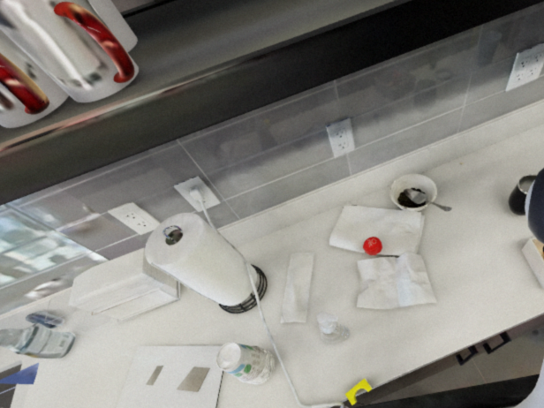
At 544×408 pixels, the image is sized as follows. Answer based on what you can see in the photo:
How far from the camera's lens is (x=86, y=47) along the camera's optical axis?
36.6 centimetres

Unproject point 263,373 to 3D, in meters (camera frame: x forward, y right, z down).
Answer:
(0.688, -0.009, 0.439)

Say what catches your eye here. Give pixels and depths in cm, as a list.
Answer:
- mug [70,30]: 35.6 cm
- white paper towel roll [211,259]: 71.7 cm
- white napkin [395,229]: 84.2 cm

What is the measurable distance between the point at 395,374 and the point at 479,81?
868 mm

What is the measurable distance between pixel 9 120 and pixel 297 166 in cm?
59.2

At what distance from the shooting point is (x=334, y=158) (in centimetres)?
87.4

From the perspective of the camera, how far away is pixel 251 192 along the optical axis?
3.006ft

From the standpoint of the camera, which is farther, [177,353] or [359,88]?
[177,353]

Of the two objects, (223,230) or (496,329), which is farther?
(223,230)

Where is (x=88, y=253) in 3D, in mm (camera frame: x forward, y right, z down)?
(985, -500, 168)

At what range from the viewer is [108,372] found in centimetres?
93.8

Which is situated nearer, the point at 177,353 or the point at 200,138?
the point at 200,138

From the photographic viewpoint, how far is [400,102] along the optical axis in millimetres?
773

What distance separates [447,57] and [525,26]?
0.230m

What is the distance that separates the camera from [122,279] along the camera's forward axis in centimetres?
89.6

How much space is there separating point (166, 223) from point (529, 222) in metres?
0.729

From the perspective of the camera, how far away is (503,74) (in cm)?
74.9

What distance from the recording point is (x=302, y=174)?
0.898 m
